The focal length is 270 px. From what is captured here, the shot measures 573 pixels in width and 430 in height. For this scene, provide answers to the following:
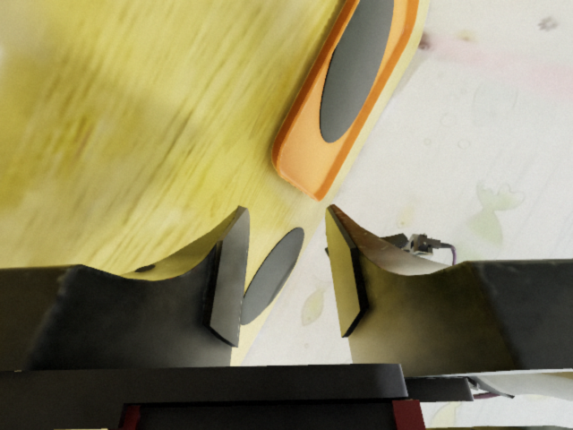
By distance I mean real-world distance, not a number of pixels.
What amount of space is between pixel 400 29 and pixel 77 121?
0.450 m

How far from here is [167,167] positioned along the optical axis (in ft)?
0.514

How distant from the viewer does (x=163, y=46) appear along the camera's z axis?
12.2cm

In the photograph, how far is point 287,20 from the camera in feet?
0.605

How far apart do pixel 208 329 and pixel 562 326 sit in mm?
83

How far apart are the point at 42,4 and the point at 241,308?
0.422 feet

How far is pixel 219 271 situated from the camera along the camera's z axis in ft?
0.298

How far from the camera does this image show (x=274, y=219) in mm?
337

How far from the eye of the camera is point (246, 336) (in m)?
0.494

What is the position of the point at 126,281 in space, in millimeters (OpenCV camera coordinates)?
(-26, 11, 45)

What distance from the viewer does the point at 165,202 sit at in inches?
6.62

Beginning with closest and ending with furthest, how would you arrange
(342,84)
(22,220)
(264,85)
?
(22,220) → (264,85) → (342,84)

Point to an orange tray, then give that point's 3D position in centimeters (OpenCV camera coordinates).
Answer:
(302, 140), at (1.7, -7.9, 29.0)

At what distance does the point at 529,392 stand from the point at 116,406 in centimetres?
42.0

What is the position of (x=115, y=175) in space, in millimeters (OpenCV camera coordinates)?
(-83, -19, 132)

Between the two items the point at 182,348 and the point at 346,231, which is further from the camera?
the point at 346,231

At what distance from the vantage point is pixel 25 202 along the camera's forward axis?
105 millimetres

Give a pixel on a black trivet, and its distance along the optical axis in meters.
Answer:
[278, 275], 0.474 meters
